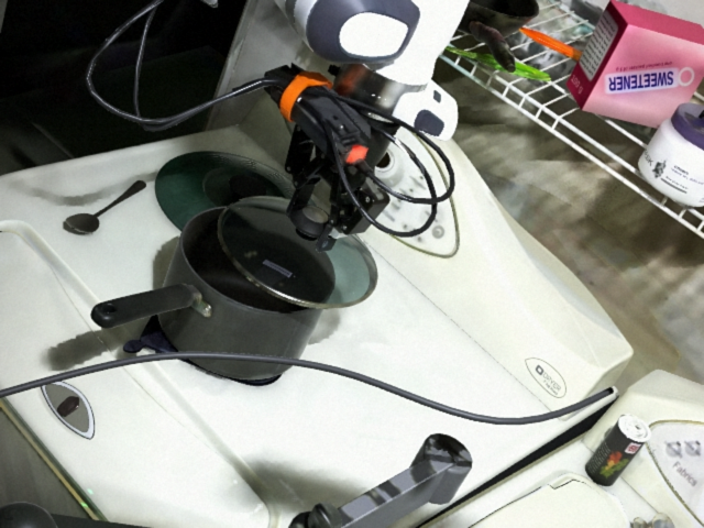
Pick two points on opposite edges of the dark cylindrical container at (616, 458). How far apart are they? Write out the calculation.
Actual size ≈ 4.1 cm
Endpoints: (598, 445), (626, 466)
Apparent size = sqrt((626 - 598)^2 + (466 - 445)^2) = 35 px
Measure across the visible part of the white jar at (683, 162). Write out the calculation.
Actual size ≈ 7.0 cm
Endpoints: (656, 190), (698, 148)
Apparent size = sqrt((698 - 656)^2 + (190 - 148)^2) = 59 px
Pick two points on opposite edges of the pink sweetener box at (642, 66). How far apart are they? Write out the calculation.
Actual size ≈ 15.6 cm
Endpoints: (583, 50), (699, 83)
Apparent size = sqrt((699 - 583)^2 + (83 - 50)^2) = 121 px
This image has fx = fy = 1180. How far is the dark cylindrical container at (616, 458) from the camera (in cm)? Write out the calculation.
Depth = focal length * actual size / apparent size = 1180 * 4.1 / 35 = 138.2 cm
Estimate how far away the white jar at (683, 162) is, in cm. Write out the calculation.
Depth = focal length * actual size / apparent size = 1180 * 7.0 / 59 = 140.0 cm
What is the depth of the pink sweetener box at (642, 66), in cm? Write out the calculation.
Depth = focal length * actual size / apparent size = 1180 * 15.6 / 121 = 152.1 cm
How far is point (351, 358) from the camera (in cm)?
146.7
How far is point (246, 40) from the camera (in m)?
2.225
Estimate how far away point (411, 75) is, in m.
1.146
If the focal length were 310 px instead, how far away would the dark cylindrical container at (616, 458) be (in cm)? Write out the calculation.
Depth = focal length * actual size / apparent size = 310 * 4.1 / 35 = 36.3 cm
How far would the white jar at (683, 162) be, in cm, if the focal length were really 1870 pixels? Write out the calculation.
Depth = focal length * actual size / apparent size = 1870 * 7.0 / 59 = 221.9 cm
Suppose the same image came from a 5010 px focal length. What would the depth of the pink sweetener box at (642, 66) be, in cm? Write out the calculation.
Depth = focal length * actual size / apparent size = 5010 * 15.6 / 121 = 645.9 cm
